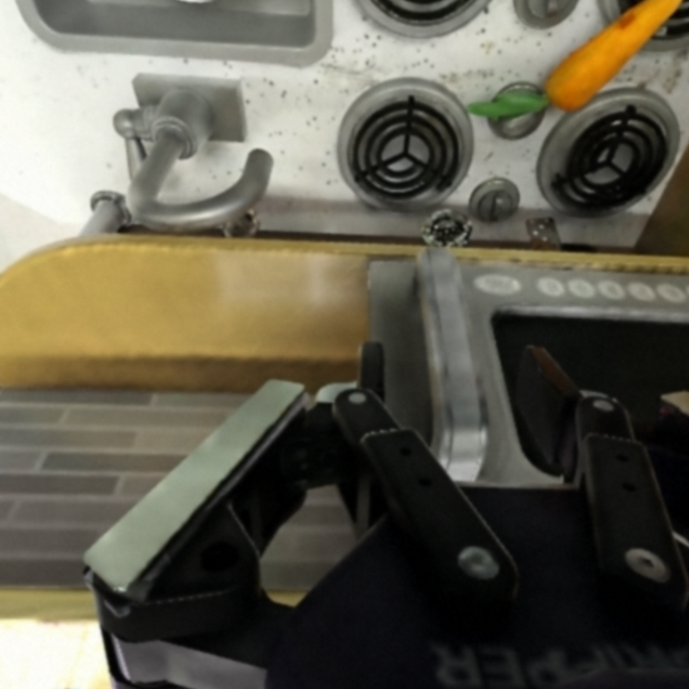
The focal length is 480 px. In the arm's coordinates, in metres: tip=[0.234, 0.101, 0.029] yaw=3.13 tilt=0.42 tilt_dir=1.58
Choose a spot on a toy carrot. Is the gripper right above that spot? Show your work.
Toy carrot: pixel (597, 52)
Going straight down, the gripper lands at: (435, 271)
Offset right in the image ≈ 0.150 m
Offset up in the image ≈ 0.022 m
Image right, in the arm's axes = (cos(yaw), sin(yaw)) = (cos(3.13), sin(3.13)) = (-1.000, 0.012)
Image up, in the arm's axes = (-sin(yaw), cos(yaw)) = (-0.012, -1.000)
Move = offset right * image right + offset up * image up = 0.150 * (-1.000, 0.012) + 0.022 * (-0.012, -1.000) = (-0.150, -0.020) m
Goal = tip + move = (0.234, 0.101) + (-0.150, -0.020) = (0.084, 0.081) m
Distance to move = sqrt((-0.150)^2 + (-0.020)^2) = 0.151 m
Lined up (within 0.02 m)? 0.151 >= 0.02, so no
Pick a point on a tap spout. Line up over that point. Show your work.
Tap spout: pixel (143, 184)
Going straight down, the gripper lands at: (435, 271)
Offset right in the image ≈ -0.185 m
Offset up in the image ≈ -0.048 m, after correcting for the viewing angle (in raw pixels, the point is above the landing spot)
Image right, in the arm's axes = (cos(yaw), sin(yaw)) = (cos(3.13), sin(3.13)) = (-1.000, 0.012)
Image up, in the arm's axes = (-sin(yaw), cos(yaw)) = (-0.012, -1.000)
Move = offset right * image right + offset up * image up = -0.185 * (-1.000, 0.012) + (-0.048) * (-0.012, -1.000) = (0.186, 0.046) m
Goal = tip + move = (0.234, 0.101) + (0.186, 0.046) = (0.420, 0.147) m
Distance to move = sqrt(0.186^2 + 0.046^2) = 0.192 m
Lined up before moving (within 0.02 m)? 0.192 >= 0.02, so no
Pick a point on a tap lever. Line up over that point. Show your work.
Tap lever: pixel (134, 128)
Going straight down, the gripper lands at: (435, 271)
Offset right in the image ≈ -0.227 m
Offset up in the image ≈ -0.054 m, after correcting for the viewing angle (in raw pixels, the point is above the landing spot)
Image right, in the arm's axes = (cos(yaw), sin(yaw)) = (cos(3.13), sin(3.13)) = (-1.000, 0.012)
Image up, in the arm's axes = (-sin(yaw), cos(yaw)) = (-0.012, -1.000)
Move = offset right * image right + offset up * image up = -0.227 * (-1.000, 0.012) + (-0.054) * (-0.012, -1.000) = (0.228, 0.051) m
Goal = tip + move = (0.234, 0.101) + (0.228, 0.051) = (0.462, 0.152) m
Distance to move = sqrt(0.228^2 + 0.051^2) = 0.234 m
Lined up before moving (within 0.02 m)? 0.234 >= 0.02, so no
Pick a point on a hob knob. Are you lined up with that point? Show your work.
Hob knob: pixel (541, 3)
Going straight down, the gripper lands at: (435, 271)
Offset right in the image ≈ 0.103 m
Offset up in the image ≈ 0.047 m
Image right, in the arm's axes = (cos(yaw), sin(yaw)) = (cos(3.13), sin(3.13)) = (-1.000, 0.012)
Image up, in the arm's axes = (-sin(yaw), cos(yaw)) = (-0.012, -1.000)
Move = offset right * image right + offset up * image up = 0.103 * (-1.000, 0.012) + 0.047 * (-0.012, -1.000) = (-0.104, -0.046) m
Goal = tip + move = (0.234, 0.101) + (-0.104, -0.046) = (0.130, 0.055) m
Distance to move = sqrt((-0.104)^2 + (-0.046)^2) = 0.114 m
Lined up (within 0.02 m)? 0.114 >= 0.02, so no
